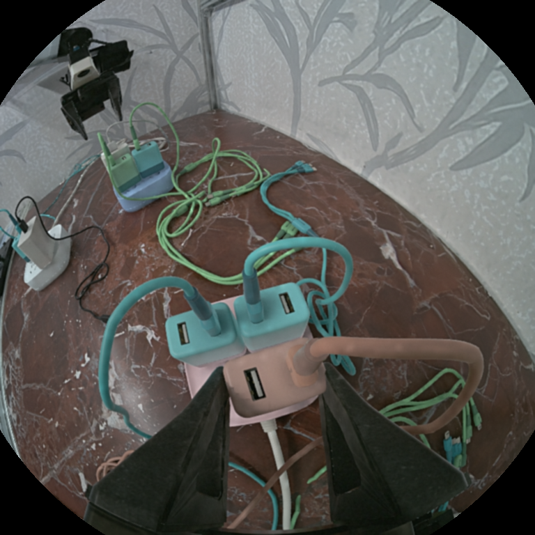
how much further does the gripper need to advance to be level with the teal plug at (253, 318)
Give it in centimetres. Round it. 2cm from the fingertips.
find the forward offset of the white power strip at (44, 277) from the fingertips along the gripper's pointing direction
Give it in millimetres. Roughly 114mm ahead of the tips.
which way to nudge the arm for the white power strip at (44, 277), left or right That's left.
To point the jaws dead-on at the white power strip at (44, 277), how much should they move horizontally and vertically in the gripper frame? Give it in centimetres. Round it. Go 33cm to the left and 1cm down.
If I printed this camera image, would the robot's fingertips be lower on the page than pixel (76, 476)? No.
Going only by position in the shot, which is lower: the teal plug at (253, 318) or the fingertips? In the shot, the fingertips appear lower than the teal plug at (253, 318).
